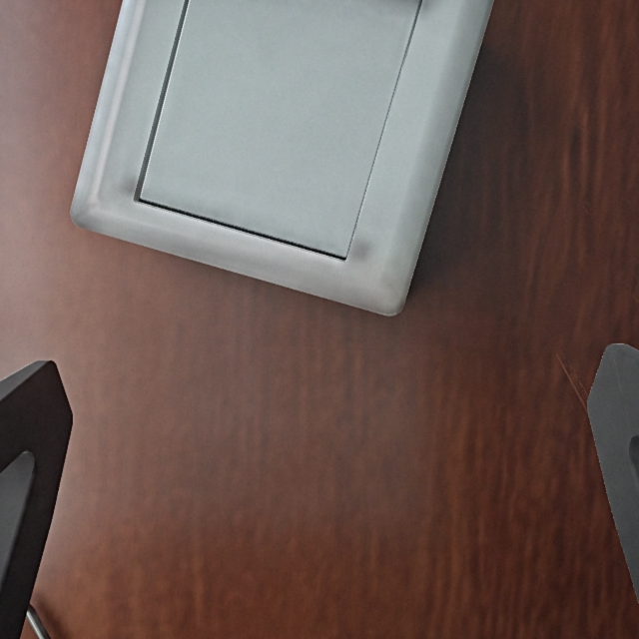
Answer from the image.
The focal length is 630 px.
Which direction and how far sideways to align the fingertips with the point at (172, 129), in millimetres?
37 mm to the left
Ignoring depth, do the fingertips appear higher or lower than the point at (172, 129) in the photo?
Lower
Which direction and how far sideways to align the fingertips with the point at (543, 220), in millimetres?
66 mm to the right
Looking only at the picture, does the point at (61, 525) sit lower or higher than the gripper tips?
Lower
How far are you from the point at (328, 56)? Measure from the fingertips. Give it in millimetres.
Around 84 mm
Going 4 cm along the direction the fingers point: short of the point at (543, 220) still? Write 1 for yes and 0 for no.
1
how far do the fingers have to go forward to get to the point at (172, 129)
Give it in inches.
Around 2.8 in
